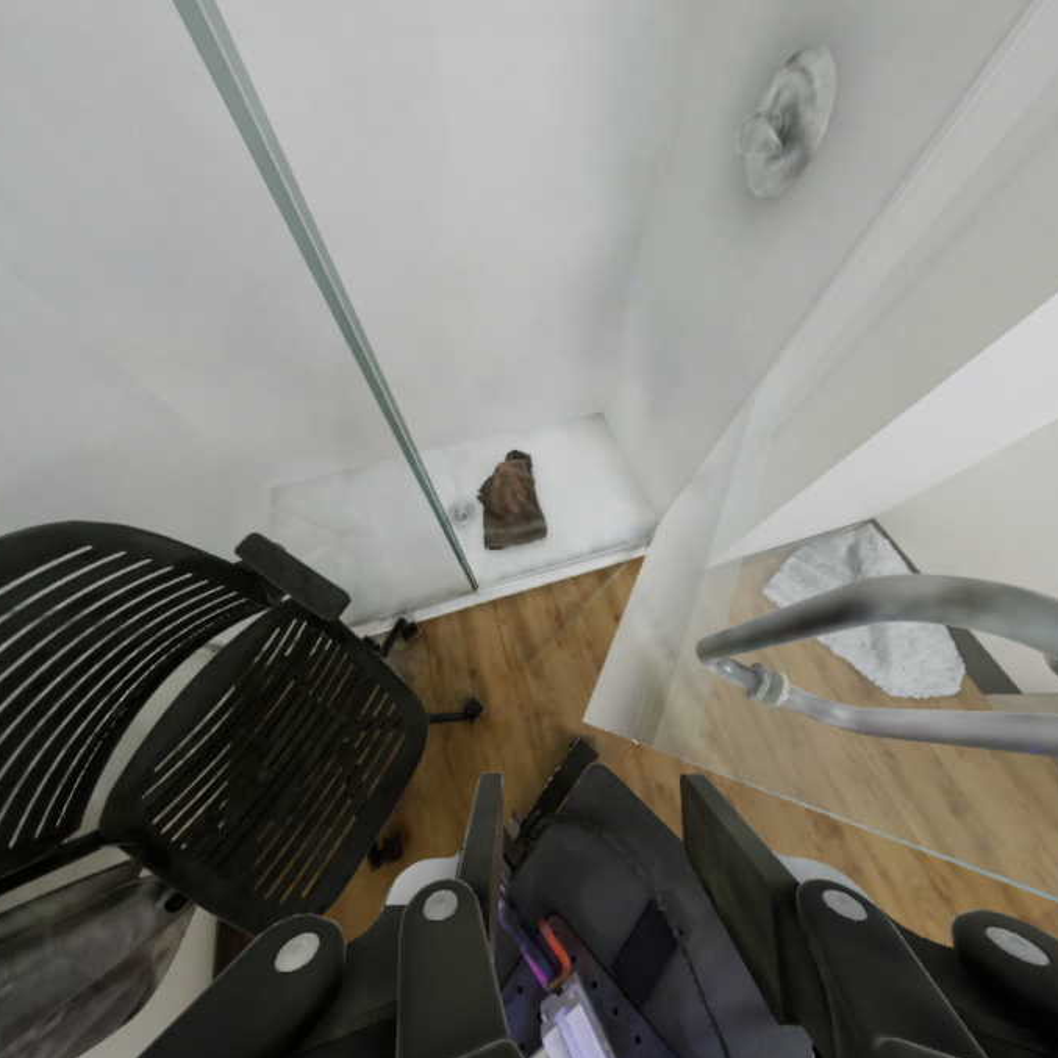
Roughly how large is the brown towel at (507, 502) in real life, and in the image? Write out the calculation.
Actual size ≈ 34.3 cm
Endpoints: (499, 464), (517, 545)
Size in pixels = √((517 - 499)² + (545 - 464)²) = 83 px
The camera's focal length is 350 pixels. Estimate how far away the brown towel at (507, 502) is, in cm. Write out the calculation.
Depth = focal length × actual size / size in pixels = 350 × 34.3 / 83 = 144.6 cm
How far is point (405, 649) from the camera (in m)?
1.20
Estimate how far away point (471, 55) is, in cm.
67.9
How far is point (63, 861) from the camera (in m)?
0.53
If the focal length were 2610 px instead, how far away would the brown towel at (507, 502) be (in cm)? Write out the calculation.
Depth = focal length × actual size / size in pixels = 2610 × 34.3 / 83 = 1078.6 cm
